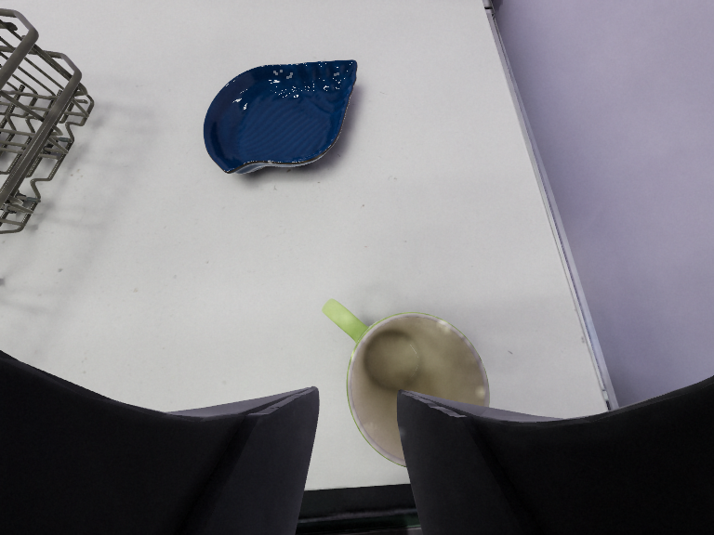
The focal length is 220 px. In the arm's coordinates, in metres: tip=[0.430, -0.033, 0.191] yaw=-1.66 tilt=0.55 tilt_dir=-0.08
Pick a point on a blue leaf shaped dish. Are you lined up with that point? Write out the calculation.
Blue leaf shaped dish: at (304, 97)
Spot straight below the gripper: (359, 351)
Gap right in the picture ≈ -0.073 m
Gap up in the picture ≈ 0.323 m
Picture right, in the arm's axes = (cos(yaw), sin(yaw)) = (cos(-1.66), sin(-1.66)) = (-0.089, -0.996)
Picture up, in the arm's axes = (-sin(yaw), cos(yaw)) = (0.996, -0.089)
Move = gap right × picture right + gap up × picture up = -0.073 × (-0.089, -0.996) + 0.323 × (0.996, -0.089) = (0.328, 0.044) m
Goal = tip + move = (0.430, -0.033) + (0.328, 0.044) = (0.758, 0.011) m
Distance to move = √(0.328² + 0.044²) = 0.331 m
Lined up (within 0.02 m)? 0.331 ≥ 0.02, so no
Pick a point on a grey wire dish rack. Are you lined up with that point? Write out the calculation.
Grey wire dish rack: at (27, 154)
Spot straight below the gripper: (359, 351)
Gap right in the picture ≈ -0.317 m
Gap up in the picture ≈ 0.181 m
Picture right, in the arm's axes = (cos(yaw), sin(yaw)) = (cos(-1.66), sin(-1.66)) = (-0.089, -0.996)
Picture up, in the arm's axes = (-sin(yaw), cos(yaw)) = (0.996, -0.089)
Move = gap right × picture right + gap up × picture up = -0.317 × (-0.089, -0.996) + 0.181 × (0.996, -0.089) = (0.208, 0.300) m
Goal = tip + move = (0.430, -0.033) + (0.208, 0.300) = (0.638, 0.267) m
Distance to move = √(0.208² + 0.300²) = 0.365 m
Lined up (within 0.02 m)? 0.365 ≥ 0.02, so no
